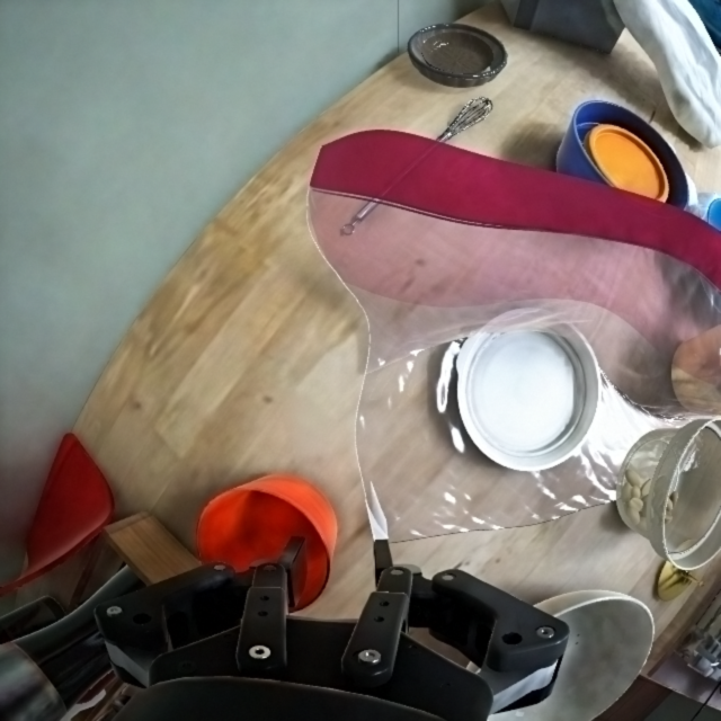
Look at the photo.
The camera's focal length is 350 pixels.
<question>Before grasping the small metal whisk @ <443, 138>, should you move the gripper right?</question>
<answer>yes</answer>
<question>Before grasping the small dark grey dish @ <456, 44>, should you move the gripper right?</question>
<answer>yes</answer>
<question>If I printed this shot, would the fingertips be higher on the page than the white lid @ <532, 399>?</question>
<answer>no</answer>
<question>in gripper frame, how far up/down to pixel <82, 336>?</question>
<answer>up 11.9 cm</answer>
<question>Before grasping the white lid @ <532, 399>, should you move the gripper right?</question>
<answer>yes</answer>
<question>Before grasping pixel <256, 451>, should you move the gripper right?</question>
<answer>no</answer>
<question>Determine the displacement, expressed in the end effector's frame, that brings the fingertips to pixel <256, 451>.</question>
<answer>left 5.6 cm; up 4.6 cm; forward 4.9 cm</answer>
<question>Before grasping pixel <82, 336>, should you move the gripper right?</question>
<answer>no</answer>
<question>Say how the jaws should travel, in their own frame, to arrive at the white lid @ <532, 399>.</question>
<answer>right 11.6 cm; up 7.8 cm; forward 3.0 cm</answer>
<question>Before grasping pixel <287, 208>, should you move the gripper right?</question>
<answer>no</answer>
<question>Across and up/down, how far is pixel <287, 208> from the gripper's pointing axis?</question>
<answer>left 4.2 cm; up 21.3 cm</answer>
